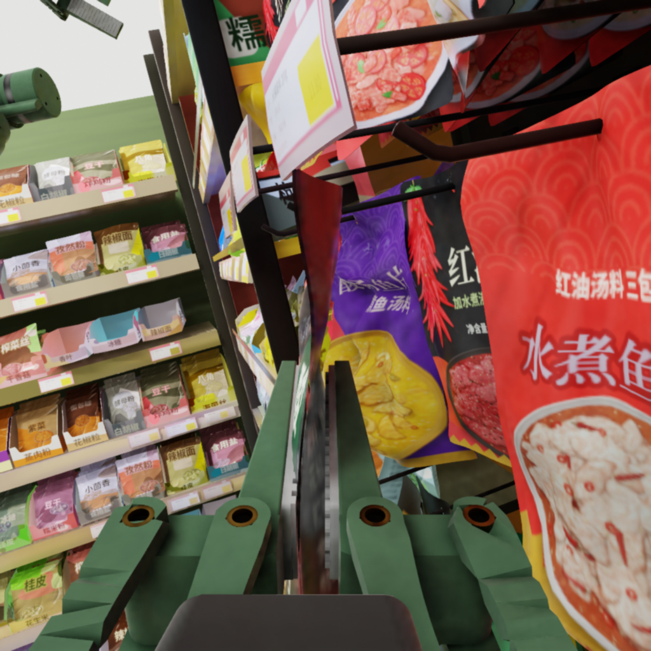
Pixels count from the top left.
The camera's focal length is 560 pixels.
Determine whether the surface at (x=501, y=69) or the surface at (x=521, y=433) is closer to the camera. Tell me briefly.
It looks like the surface at (x=521, y=433) is nearer.
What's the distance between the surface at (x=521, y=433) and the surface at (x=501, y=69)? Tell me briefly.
Approximately 28.0cm.
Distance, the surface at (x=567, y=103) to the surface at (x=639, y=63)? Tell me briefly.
Close to 8.4cm.
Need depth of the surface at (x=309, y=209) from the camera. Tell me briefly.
Looks like 12.3cm.
